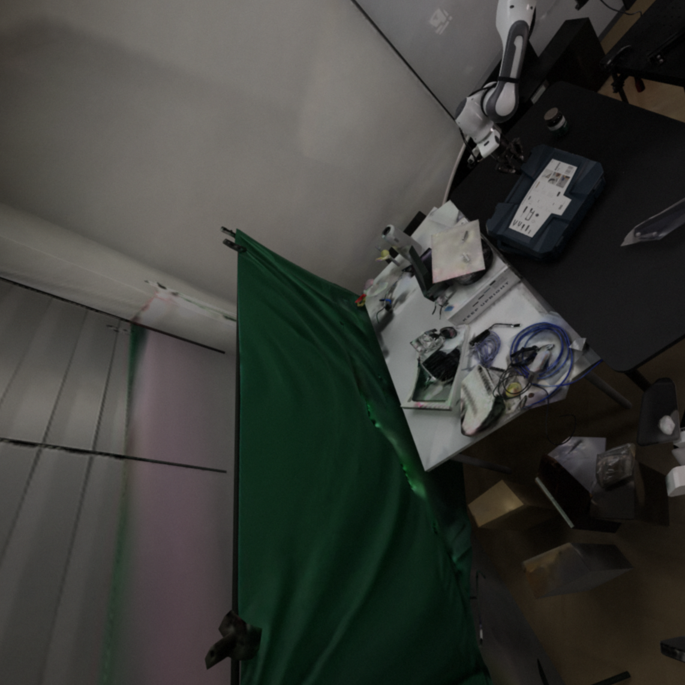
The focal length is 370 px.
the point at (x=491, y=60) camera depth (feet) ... 7.7
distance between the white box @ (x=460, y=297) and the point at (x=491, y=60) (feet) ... 6.0
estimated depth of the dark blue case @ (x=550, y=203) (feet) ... 4.4
